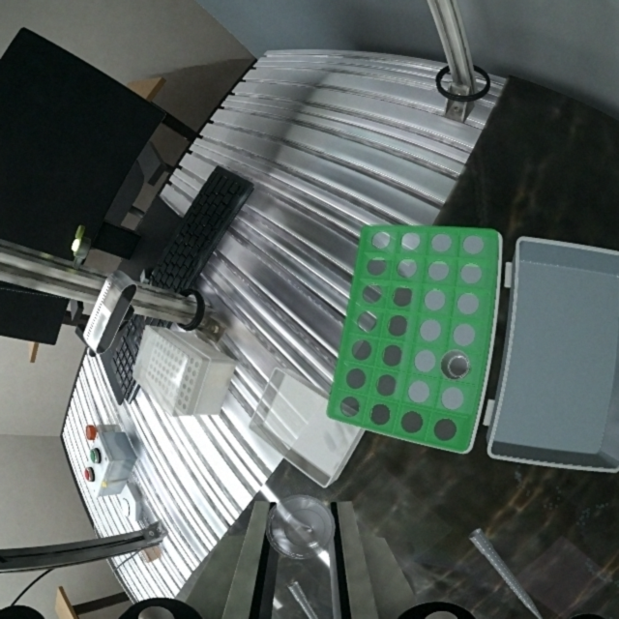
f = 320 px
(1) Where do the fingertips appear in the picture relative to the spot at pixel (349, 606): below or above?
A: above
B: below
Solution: A
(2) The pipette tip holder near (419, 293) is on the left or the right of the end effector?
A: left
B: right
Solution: B
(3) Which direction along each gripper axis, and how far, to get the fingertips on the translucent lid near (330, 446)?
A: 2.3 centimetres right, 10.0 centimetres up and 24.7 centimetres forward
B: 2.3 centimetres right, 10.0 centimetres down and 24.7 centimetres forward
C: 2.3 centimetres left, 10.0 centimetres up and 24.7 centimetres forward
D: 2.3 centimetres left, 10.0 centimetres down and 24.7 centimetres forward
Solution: B
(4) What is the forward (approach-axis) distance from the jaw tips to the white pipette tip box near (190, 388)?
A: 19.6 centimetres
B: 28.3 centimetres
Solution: B
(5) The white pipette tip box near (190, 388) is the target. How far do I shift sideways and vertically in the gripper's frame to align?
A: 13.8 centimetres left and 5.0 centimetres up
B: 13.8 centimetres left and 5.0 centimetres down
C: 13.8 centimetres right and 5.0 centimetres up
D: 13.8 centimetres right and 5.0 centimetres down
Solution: B
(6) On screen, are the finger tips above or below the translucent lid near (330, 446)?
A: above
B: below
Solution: B
